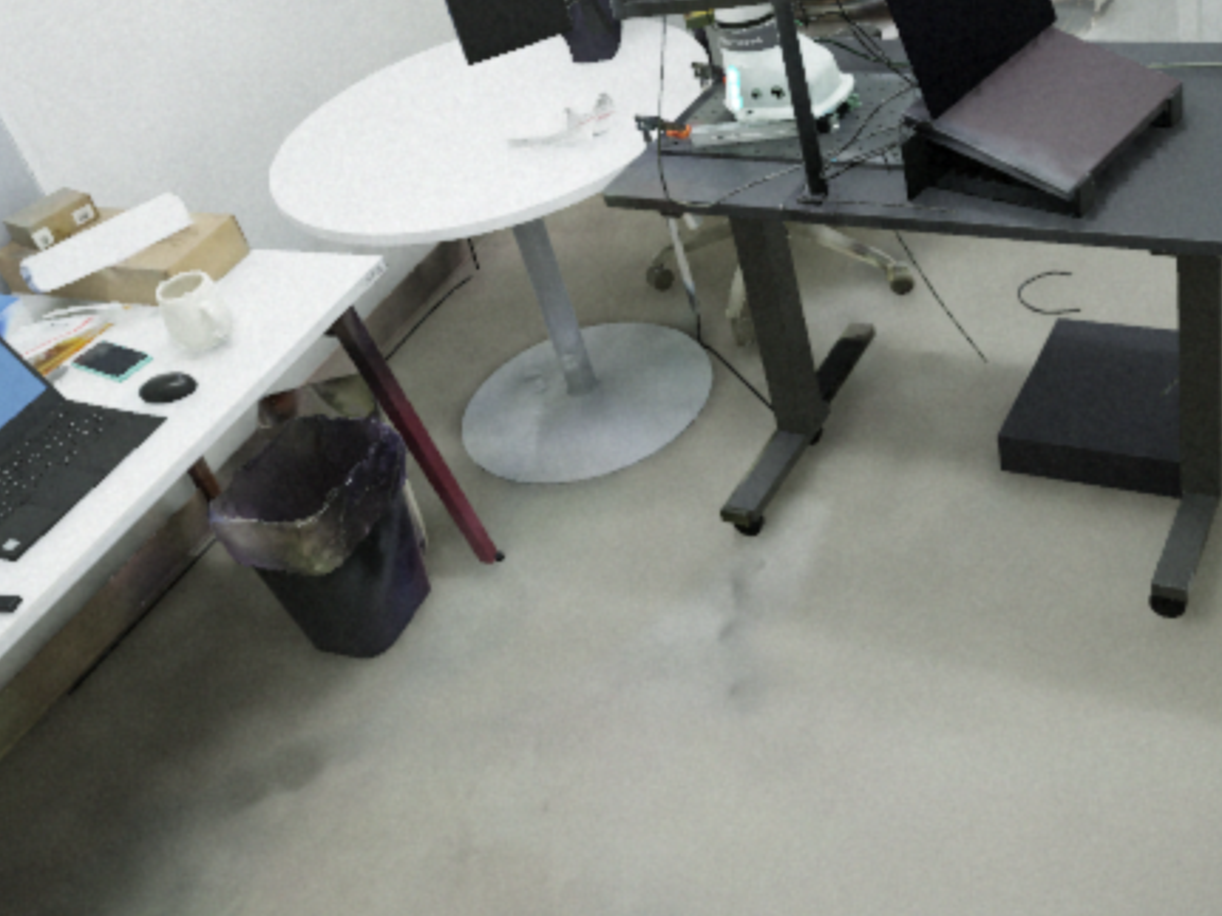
The distance of the bin @ (x=327, y=545) from the laptop @ (x=1081, y=89) is about 1.51 meters.
The width of the bin @ (x=327, y=545) is 0.44 meters.
For the bin @ (x=327, y=545) versus the laptop @ (x=1081, y=89), closer to the camera is the laptop.
From the viewpoint of this photo, the long white box @ (x=174, y=214) is 2.51 meters away.
The real-world distance between the long white box @ (x=174, y=214) and the white mug @ (x=188, y=293) is approximately 0.34 meters.
